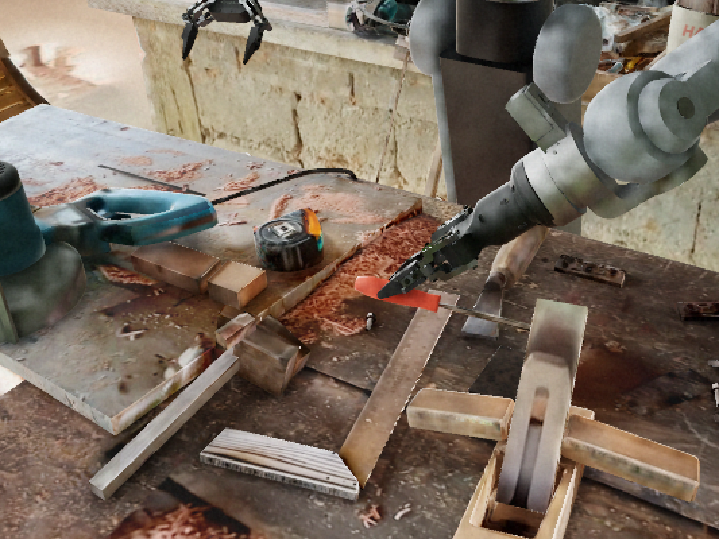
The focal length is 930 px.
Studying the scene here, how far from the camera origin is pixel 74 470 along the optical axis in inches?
34.31

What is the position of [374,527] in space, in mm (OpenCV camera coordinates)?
(13, 220, 795)

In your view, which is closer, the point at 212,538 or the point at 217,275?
the point at 212,538

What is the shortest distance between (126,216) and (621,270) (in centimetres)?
61.3

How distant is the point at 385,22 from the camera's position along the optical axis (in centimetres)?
222.5

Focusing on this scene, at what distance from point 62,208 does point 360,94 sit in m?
1.62

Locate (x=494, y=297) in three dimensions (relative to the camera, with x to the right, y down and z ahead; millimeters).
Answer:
(150, 31, 1044)

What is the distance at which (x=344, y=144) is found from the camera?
9.267ft

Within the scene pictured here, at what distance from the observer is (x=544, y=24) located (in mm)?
1343

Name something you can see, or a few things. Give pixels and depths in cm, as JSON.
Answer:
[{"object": "brown block", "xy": [178, 259], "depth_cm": 110.3}, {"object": "wooden hand plane", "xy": [538, 438], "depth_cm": 78.5}, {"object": "ruler", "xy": [386, 399], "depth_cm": 92.9}, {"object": "wooden block", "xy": [227, 287], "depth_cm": 103.7}, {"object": "wooden marking gauge", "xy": [273, 357], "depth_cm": 91.3}, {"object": "black tape measure", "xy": [296, 241], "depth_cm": 108.6}]

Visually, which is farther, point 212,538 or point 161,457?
point 161,457

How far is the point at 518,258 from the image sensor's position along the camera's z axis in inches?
42.46

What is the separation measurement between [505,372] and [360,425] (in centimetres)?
16.2

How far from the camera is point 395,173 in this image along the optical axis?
9.062 ft

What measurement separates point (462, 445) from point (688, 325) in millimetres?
310

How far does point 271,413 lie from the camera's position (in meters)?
0.93

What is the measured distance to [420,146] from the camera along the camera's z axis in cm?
264.9

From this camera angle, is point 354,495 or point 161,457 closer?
point 354,495
